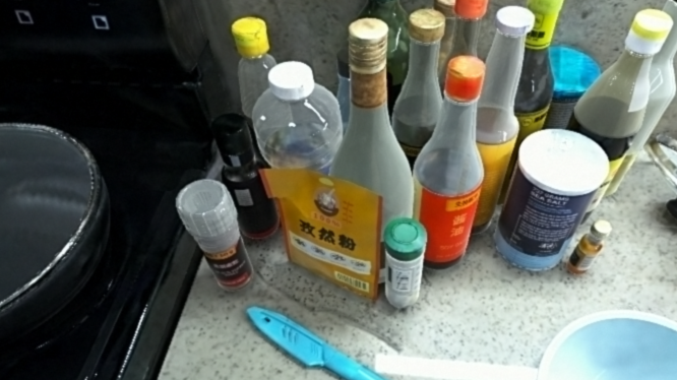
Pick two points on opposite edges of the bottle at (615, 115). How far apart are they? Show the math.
True size ≈ 6.5 cm
Endpoints: (582, 96), (640, 129)
Apparent size = √((640 − 582)² + (129 − 96)²) = 67 px
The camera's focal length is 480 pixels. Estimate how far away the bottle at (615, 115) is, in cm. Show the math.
Depth = focal length × true size / apparent size = 480 × 6.5 / 67 = 46.6 cm
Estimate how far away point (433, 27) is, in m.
0.406
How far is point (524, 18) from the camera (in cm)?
38.9
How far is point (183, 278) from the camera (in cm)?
53.1
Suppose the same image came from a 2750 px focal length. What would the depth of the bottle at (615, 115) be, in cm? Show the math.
Depth = focal length × true size / apparent size = 2750 × 6.5 / 67 = 266.8 cm
